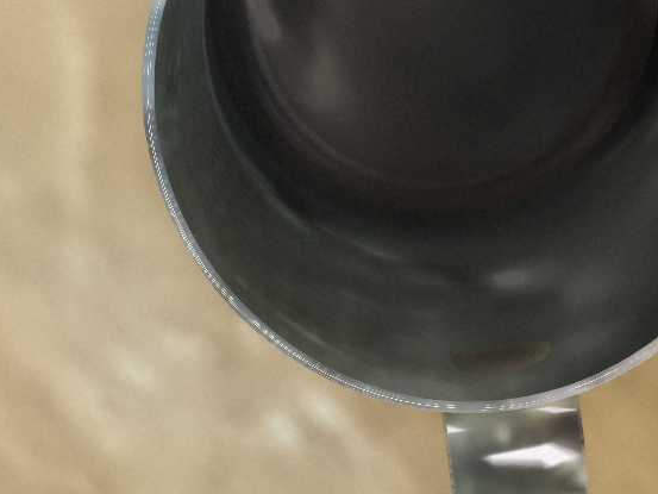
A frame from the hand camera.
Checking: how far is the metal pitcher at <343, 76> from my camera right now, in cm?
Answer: 21.9
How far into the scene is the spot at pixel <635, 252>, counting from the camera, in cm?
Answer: 16.6
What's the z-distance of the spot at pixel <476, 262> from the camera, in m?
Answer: 0.192
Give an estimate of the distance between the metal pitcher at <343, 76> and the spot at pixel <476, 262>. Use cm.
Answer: 4.5
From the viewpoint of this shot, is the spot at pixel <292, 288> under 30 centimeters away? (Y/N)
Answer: Y
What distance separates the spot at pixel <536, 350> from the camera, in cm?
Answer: 15.6
